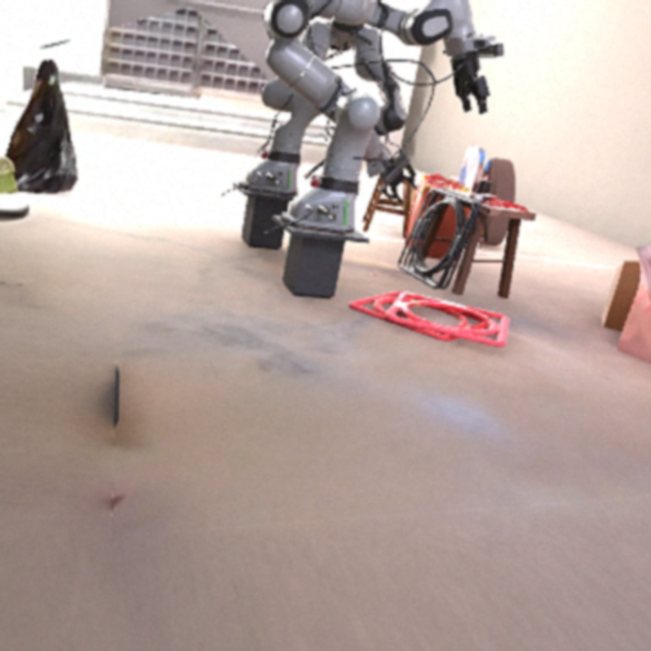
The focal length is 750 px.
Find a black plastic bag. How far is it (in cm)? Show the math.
Position in the image: (46, 120)
Opposite edges: (11, 134), (68, 122)
Apparent span = √((68 - 11)² + (134 - 122)²) = 58 px
Physical span ≈ 26.9 cm
Depth = focal length · physical span / apparent span = 750 · 26.9 / 58 = 347.8 cm
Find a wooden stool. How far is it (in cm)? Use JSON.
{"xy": [467, 259], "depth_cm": 255.0}
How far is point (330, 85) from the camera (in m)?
2.108
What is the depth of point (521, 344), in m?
2.124
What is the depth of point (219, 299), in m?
2.126
